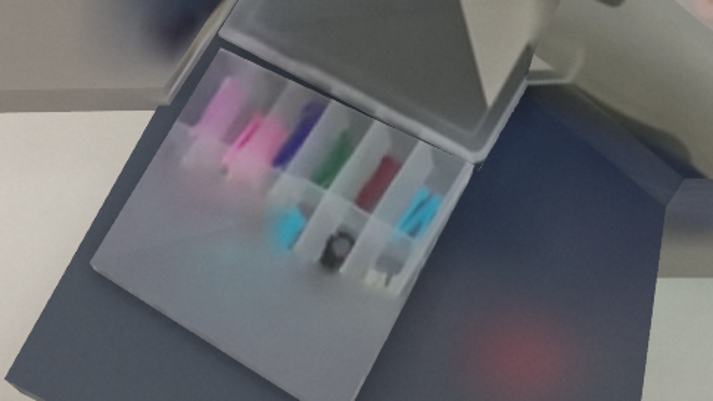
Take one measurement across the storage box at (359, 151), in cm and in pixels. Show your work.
True size ≈ 24.1 cm
Edge pixels: (207, 68), (455, 204)
Size in the image = √((455 − 207)² + (204 − 68)²) = 283 px
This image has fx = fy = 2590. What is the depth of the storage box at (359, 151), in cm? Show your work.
Depth = focal length × true size ÷ size in the image = 2590 × 24.1 ÷ 283 = 220.6 cm
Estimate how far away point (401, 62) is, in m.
2.226
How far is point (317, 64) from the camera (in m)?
2.231
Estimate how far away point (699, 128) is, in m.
2.094
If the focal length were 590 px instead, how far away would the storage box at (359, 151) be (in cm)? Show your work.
Depth = focal length × true size ÷ size in the image = 590 × 24.1 ÷ 283 = 50.2 cm
